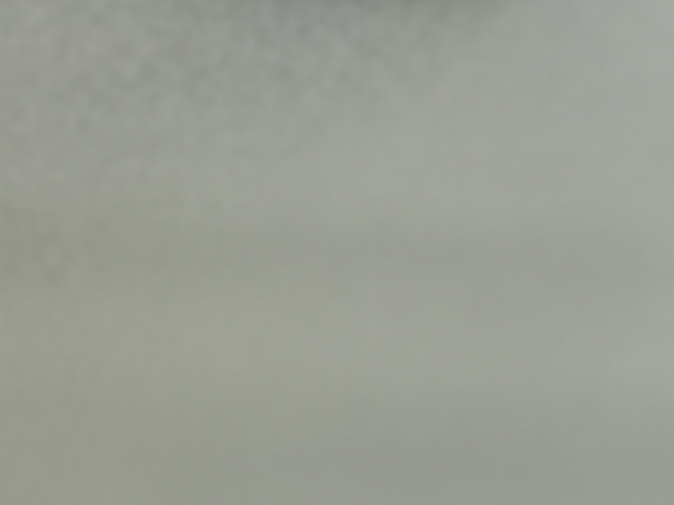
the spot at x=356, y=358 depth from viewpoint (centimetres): 27.4
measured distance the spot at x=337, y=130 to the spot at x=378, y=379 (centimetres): 4.4
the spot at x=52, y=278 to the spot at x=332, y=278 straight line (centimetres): 4.7
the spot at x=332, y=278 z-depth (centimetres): 27.8
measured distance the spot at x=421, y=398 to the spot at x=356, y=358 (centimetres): 1.2
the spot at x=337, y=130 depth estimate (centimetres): 28.5
